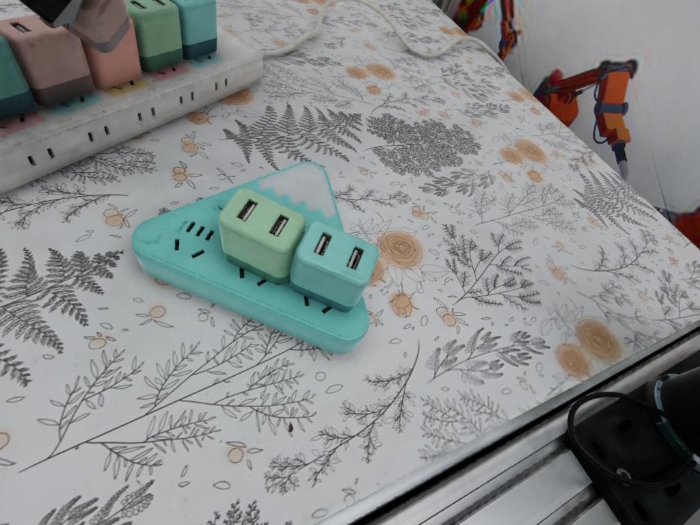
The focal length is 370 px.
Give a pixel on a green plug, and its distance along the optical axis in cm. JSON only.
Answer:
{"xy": [254, 229], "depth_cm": 18.6}

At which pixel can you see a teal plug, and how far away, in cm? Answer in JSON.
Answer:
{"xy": [345, 268], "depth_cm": 18.6}

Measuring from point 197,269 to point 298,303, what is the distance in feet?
0.20

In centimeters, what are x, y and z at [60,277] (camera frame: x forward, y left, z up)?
(22.5, 17.4, -0.9)

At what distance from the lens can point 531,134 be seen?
50.8 centimetres

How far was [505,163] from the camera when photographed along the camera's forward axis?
44.3 centimetres

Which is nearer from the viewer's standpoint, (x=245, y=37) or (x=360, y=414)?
(x=360, y=414)

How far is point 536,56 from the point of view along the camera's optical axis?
64.4cm

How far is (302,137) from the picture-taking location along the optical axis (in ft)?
1.21

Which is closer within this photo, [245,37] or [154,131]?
[154,131]

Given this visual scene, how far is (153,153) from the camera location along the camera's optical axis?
0.30m

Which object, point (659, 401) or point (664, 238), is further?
point (664, 238)

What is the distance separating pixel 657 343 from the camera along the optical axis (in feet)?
1.17

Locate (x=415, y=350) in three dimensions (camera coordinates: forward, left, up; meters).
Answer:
(0.260, -0.045, -0.061)

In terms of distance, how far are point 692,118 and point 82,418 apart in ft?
2.29

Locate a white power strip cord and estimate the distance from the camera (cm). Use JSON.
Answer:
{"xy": [319, 26], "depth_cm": 49.9}

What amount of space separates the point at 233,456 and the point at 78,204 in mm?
200

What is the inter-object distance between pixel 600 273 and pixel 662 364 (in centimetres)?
9.2

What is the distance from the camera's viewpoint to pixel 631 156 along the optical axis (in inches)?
21.58

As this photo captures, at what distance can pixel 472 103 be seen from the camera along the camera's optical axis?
516 mm
